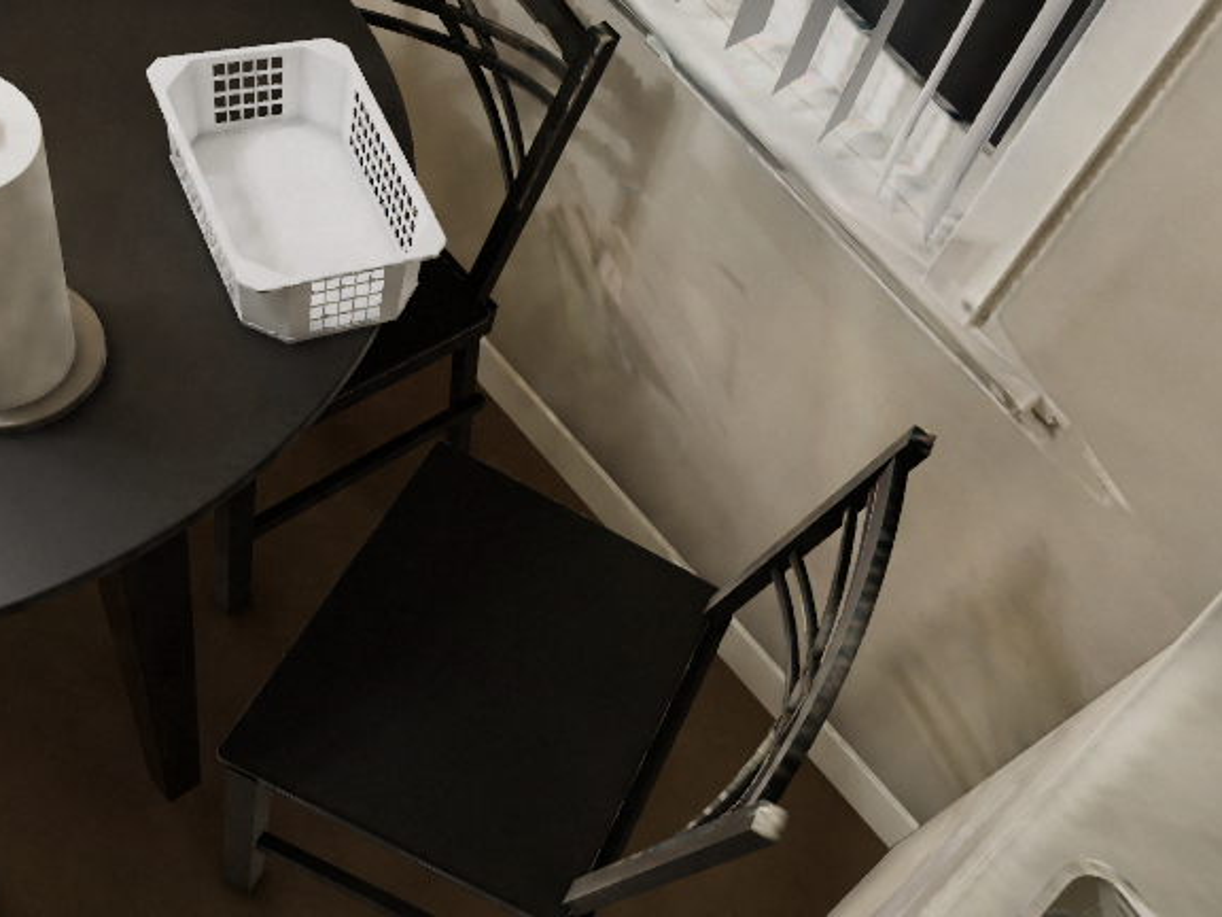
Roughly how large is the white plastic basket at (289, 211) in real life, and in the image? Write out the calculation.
Actual span ~ 29.6 cm
Opposite edges: (243, 49), (363, 326)
Apparent span = sqrt((363 - 243)**2 + (326 - 49)**2) = 302 px
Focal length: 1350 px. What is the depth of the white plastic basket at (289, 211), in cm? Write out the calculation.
Depth = focal length * actual span / apparent span = 1350 * 29.6 / 302 = 132.3 cm
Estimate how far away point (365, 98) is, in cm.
132.8
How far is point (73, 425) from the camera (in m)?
1.17
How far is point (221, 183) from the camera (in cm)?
134.2
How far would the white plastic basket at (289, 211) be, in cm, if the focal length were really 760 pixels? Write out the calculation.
Depth = focal length * actual span / apparent span = 760 * 29.6 / 302 = 74.5 cm
